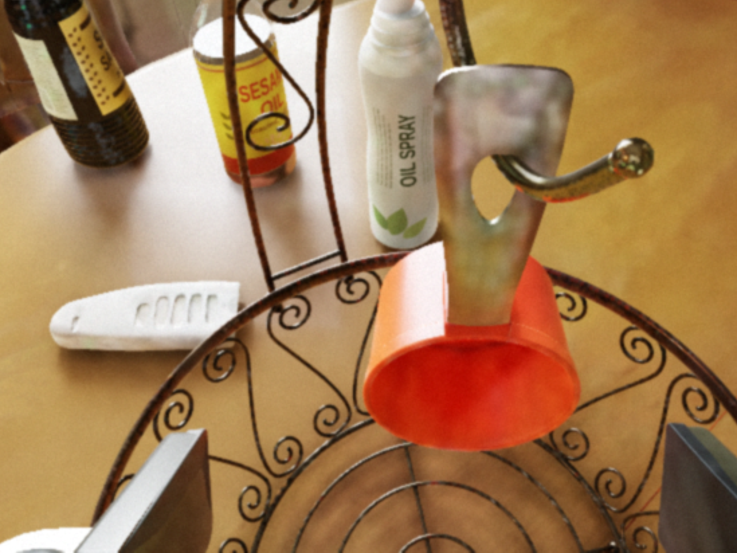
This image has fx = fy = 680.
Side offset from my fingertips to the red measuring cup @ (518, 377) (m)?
0.028 to the right

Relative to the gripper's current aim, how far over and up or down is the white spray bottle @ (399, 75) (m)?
0.008 to the left, then 0.095 up

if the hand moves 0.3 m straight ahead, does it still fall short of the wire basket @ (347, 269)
no

